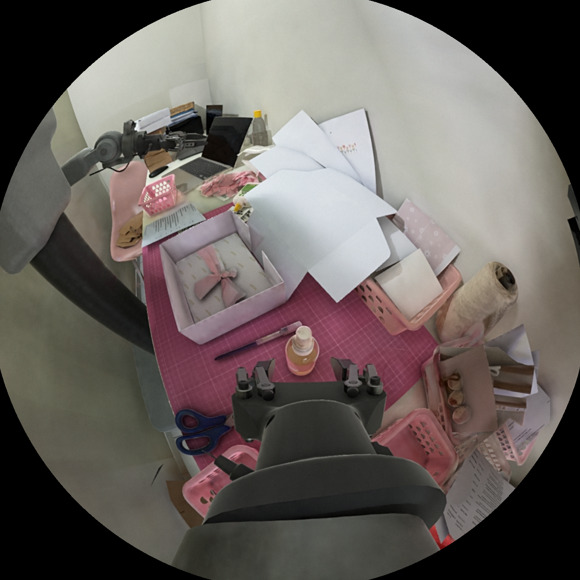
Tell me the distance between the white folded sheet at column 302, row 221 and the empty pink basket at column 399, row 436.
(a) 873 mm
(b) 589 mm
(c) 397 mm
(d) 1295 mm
c
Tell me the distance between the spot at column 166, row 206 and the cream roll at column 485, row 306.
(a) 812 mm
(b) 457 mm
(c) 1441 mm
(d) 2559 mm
a
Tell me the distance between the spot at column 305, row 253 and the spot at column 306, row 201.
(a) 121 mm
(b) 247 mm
a
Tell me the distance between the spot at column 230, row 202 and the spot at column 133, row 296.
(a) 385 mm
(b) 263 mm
a
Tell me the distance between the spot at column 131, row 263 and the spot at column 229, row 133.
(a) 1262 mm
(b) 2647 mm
a
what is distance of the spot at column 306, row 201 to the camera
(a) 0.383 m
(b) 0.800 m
a
